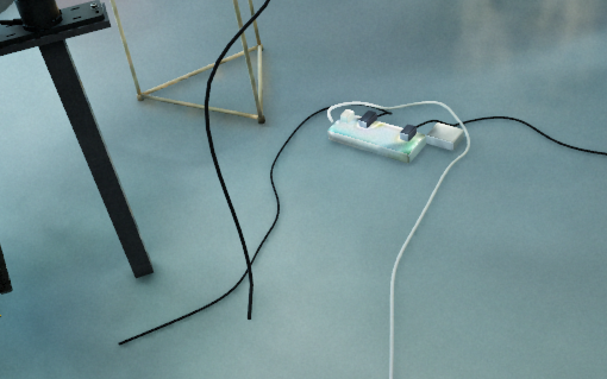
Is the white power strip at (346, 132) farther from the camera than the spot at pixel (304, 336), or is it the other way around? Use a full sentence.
Looking at the white power strip at (346, 132) and the spot at pixel (304, 336), the one further back is the white power strip at (346, 132).
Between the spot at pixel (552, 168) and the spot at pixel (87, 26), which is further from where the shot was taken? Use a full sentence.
Checking the spot at pixel (87, 26) against the spot at pixel (552, 168), the farther from the camera turns out to be the spot at pixel (552, 168).
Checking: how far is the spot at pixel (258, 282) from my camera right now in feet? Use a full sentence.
The camera is separated from the spot at pixel (258, 282) by 4.9 feet.
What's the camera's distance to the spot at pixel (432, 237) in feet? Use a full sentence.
Looking through the camera, the spot at pixel (432, 237) is about 5.0 feet away.
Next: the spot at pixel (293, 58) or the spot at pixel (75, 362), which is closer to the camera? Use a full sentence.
Of the spot at pixel (75, 362) and the spot at pixel (293, 58), the one nearer the lens is the spot at pixel (75, 362).
